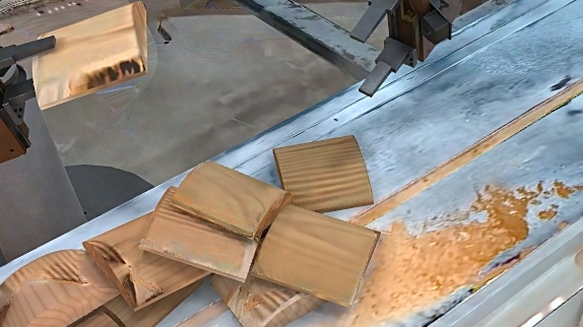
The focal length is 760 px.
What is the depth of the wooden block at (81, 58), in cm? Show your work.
Physical size ≈ 11.2 cm
Opposite edges: (32, 75), (146, 36)
Size in pixels = sqrt((146 - 32)^2 + (75 - 36)^2) = 120 px
Distance = focal length * physical size / size in pixels = 760 * 11.2 / 120 = 70.9 cm
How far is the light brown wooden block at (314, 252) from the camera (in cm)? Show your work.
Physical size ≈ 10.8 cm
Opposite edges: (265, 236), (365, 270)
Size in pixels = sqrt((365 - 265)^2 + (270 - 236)^2) = 106 px
Distance = focal length * physical size / size in pixels = 760 * 10.8 / 106 = 77.4 cm
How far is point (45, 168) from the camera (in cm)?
139.7
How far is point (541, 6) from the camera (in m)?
1.18
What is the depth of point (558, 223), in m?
0.83
